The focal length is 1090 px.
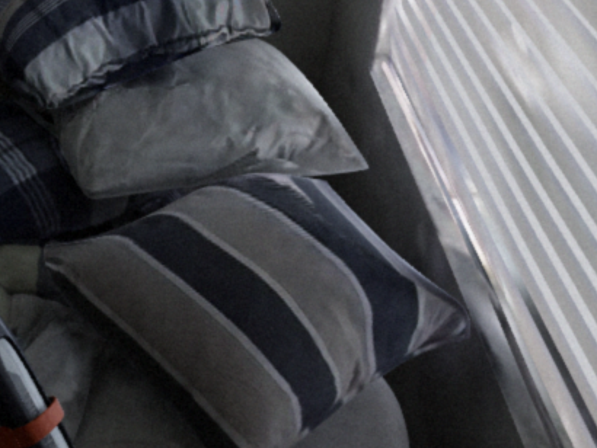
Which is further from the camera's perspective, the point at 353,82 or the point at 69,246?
the point at 353,82

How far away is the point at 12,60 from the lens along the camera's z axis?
5.494 ft

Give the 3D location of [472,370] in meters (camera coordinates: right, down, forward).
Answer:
(0.239, 0.201, 1.500)

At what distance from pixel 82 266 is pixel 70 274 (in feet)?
0.07

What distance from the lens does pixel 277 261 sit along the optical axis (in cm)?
138.7

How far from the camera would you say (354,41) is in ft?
7.82

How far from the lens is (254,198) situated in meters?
1.51

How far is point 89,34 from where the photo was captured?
1683 millimetres

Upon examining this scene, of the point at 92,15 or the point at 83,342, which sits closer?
the point at 83,342

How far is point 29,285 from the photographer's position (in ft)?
5.18

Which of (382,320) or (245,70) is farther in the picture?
(245,70)

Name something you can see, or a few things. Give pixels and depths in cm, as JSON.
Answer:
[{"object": "striped pillow", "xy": [252, 314], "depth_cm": 132.4}]

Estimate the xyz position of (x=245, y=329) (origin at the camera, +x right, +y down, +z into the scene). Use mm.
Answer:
(-64, 127, 1313)

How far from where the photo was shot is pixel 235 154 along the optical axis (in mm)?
1677

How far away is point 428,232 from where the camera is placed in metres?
1.74

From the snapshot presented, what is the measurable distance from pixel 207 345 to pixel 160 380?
0.249 ft

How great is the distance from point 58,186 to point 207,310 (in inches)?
16.74

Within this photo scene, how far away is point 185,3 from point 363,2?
65.7cm
